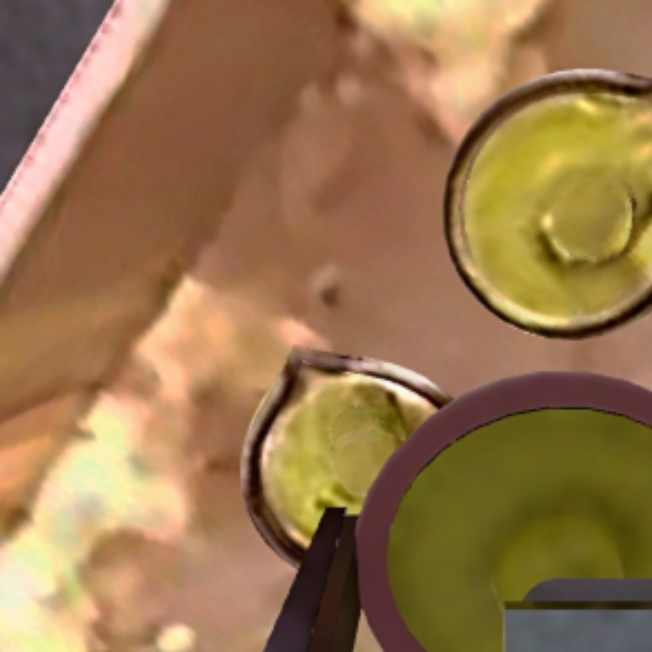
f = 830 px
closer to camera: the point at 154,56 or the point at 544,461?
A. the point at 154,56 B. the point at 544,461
B

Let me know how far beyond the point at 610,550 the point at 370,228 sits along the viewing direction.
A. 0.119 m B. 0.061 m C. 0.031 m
A

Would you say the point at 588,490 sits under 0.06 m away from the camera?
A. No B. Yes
A

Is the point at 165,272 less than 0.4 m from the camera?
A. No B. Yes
B

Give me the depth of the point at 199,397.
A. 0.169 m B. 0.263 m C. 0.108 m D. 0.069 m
B

